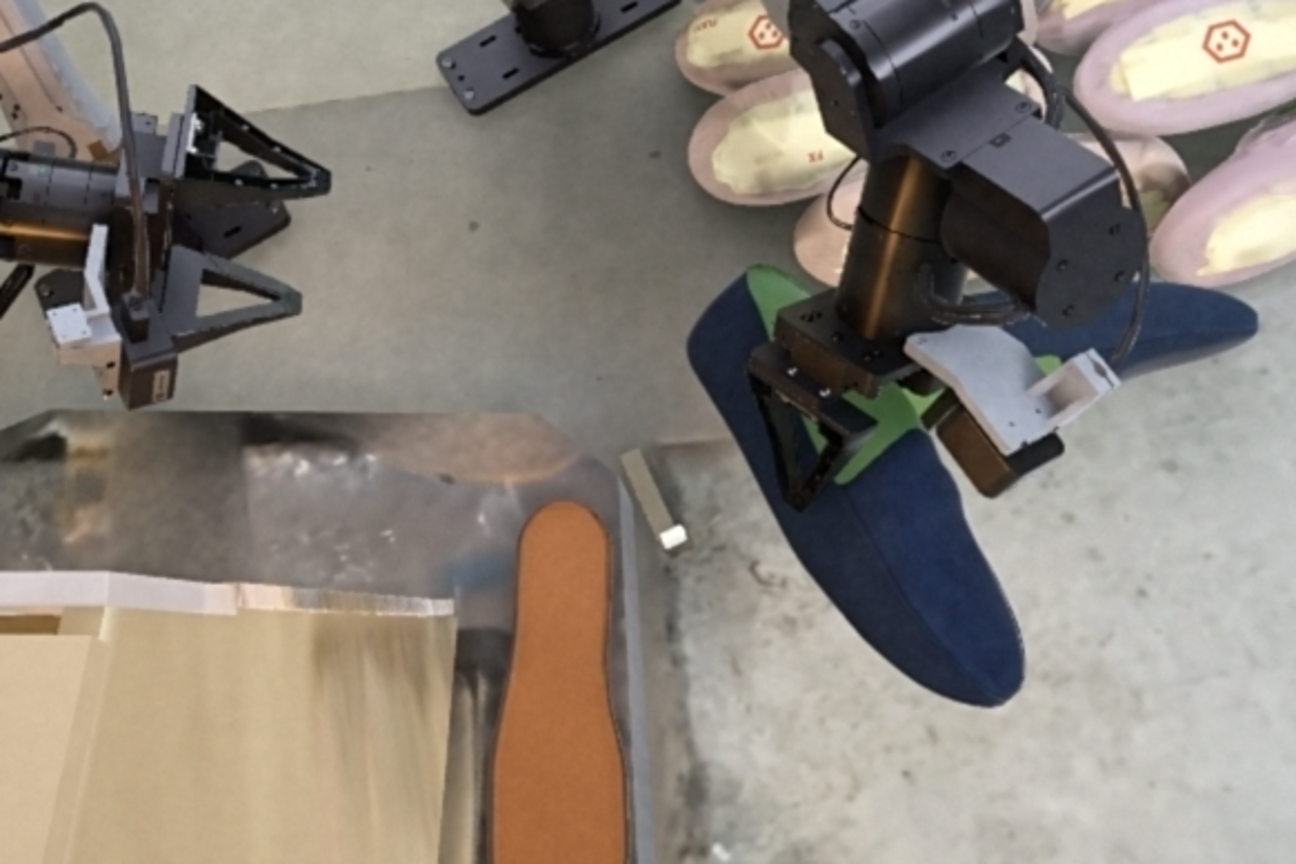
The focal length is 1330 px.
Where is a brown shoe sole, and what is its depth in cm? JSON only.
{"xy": [534, 749], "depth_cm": 75.0}
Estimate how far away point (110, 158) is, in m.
0.890
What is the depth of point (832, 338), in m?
0.617
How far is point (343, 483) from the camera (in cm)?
85.6
